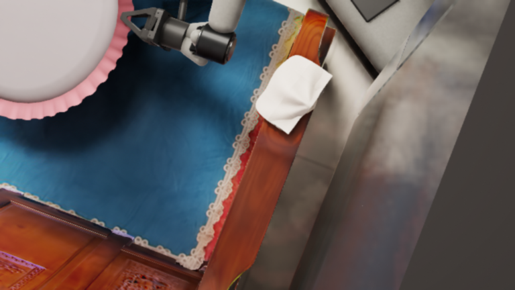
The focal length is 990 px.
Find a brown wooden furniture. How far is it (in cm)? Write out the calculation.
Position in the image: (279, 159)
Edge pixels: (236, 191), (275, 207)
Apparent span = sqrt((275 - 236)^2 + (207 - 191)^2) = 42 px
Physical span ≈ 7.7 cm
Distance = focal length * physical span / apparent span = 990 * 7.7 / 42 = 181.5 cm
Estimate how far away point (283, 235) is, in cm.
243.2
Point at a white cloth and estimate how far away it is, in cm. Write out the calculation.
Position in the image: (285, 99)
Edge pixels: (273, 124), (312, 61)
Apparent span = sqrt((312 - 273)^2 + (124 - 61)^2) = 74 px
Physical span ≈ 13.2 cm
Distance = focal length * physical span / apparent span = 990 * 13.2 / 74 = 176.6 cm
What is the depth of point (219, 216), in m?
2.021
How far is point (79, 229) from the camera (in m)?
1.948
